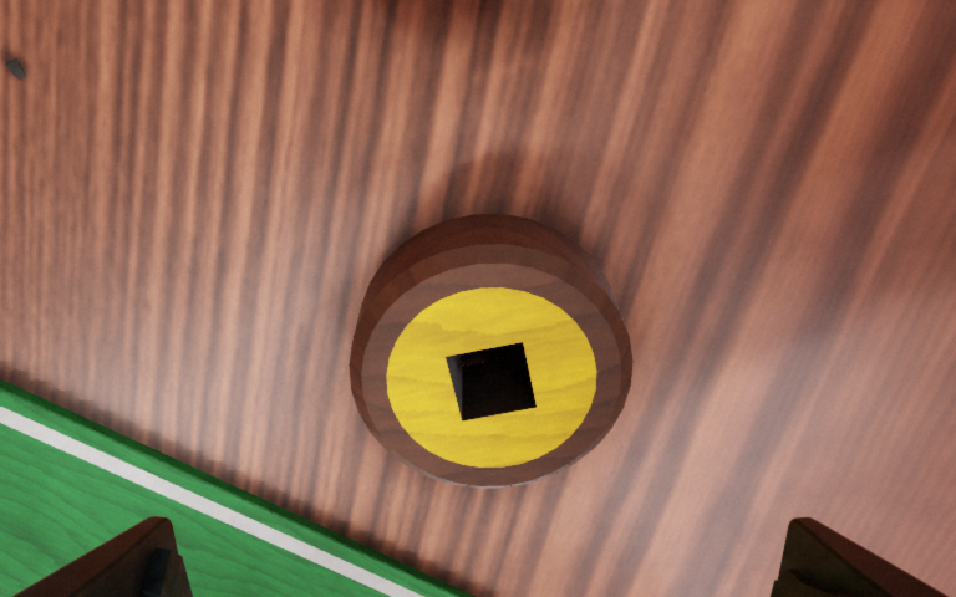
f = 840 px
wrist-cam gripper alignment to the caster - Right by 9 mm; up by 23 mm
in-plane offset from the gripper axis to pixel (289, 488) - Left by 42 mm; down by 37 mm
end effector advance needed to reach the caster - 41 mm
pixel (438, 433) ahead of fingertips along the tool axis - 41 mm
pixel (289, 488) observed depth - 187 mm
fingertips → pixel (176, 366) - 87 mm
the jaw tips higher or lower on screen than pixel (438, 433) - Lower
